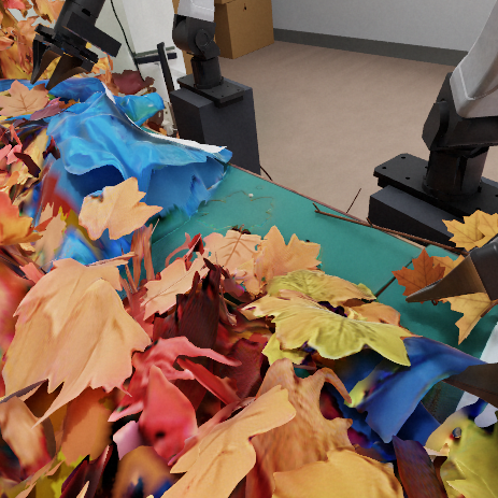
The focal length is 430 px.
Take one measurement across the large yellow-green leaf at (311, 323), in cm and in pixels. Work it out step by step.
Physical size ≈ 13.4 cm
Opposite edges: (238, 311), (402, 340)
Size in pixels = √((402 − 238)² + (340 − 311)²) = 167 px
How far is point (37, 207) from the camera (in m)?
0.539
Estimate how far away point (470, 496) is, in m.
0.215
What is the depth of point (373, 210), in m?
0.583
